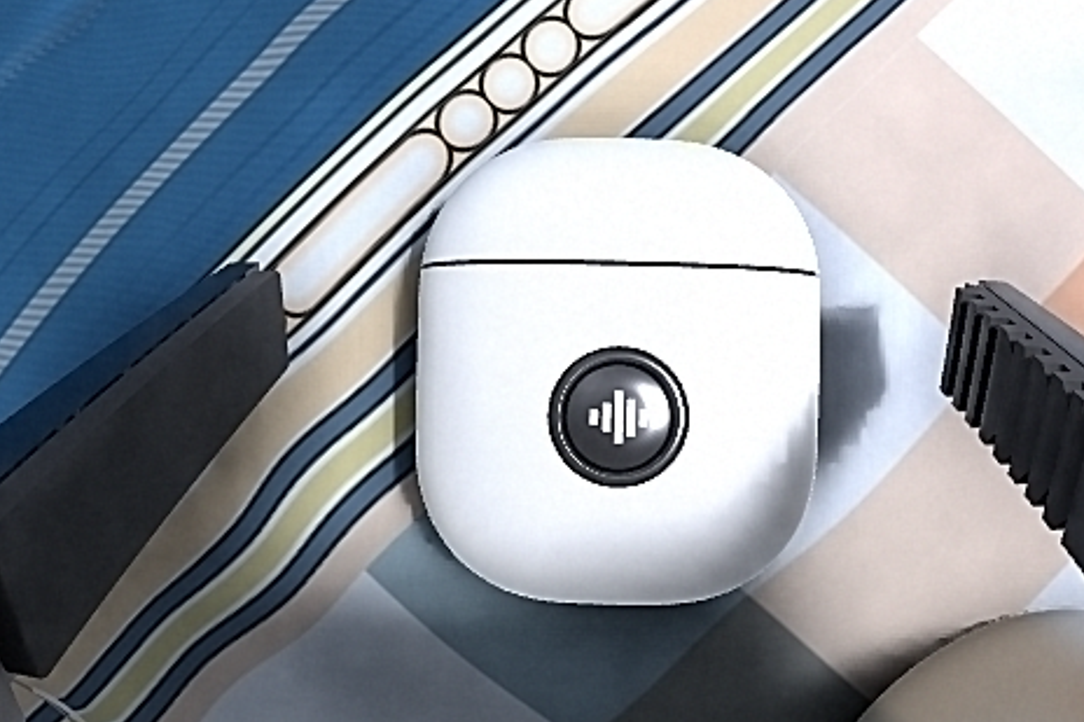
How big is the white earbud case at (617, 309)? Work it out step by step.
True size: about 5.3 cm
Opposite edges: (617, 137), (617, 604)
Apparent size = 604 - 137 = 467 px
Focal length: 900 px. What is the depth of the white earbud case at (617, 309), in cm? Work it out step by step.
Depth = focal length * true size / apparent size = 900 * 5.3 / 467 = 10.2 cm
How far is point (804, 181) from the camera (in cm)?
11.6
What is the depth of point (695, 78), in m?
0.117
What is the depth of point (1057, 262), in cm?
11.6
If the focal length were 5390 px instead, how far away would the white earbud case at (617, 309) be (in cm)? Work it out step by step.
Depth = focal length * true size / apparent size = 5390 * 5.3 / 467 = 61.2 cm
